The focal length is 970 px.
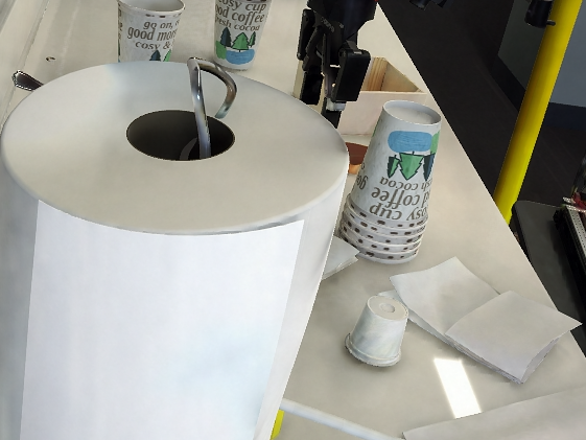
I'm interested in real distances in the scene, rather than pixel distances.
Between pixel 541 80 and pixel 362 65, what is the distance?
1550 millimetres

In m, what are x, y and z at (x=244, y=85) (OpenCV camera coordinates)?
(-0.023, -0.066, 0.471)

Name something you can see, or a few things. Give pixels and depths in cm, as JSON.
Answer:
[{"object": "cup", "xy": [367, 237], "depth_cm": 99.7}, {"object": "white cable", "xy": [340, 424], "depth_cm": 61.9}, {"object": "white folded paper", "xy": [477, 323], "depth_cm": 90.4}]

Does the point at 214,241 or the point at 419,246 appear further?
the point at 419,246

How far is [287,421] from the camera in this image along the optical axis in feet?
2.505

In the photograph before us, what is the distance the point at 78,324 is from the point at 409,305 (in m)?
0.569

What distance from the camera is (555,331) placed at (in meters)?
0.899

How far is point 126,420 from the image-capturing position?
0.403 meters

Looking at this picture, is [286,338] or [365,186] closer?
[286,338]

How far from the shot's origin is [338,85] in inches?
40.11

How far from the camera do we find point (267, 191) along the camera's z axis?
1.270ft

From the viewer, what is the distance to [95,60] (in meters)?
1.346

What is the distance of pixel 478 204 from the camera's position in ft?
3.847

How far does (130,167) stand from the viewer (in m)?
0.392

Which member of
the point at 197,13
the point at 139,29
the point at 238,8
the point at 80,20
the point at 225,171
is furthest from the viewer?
the point at 197,13

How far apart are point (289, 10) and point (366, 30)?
0.463 ft

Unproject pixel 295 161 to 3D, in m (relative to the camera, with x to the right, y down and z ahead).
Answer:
(0.001, -0.025, 0.411)

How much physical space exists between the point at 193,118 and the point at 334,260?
1.705 ft
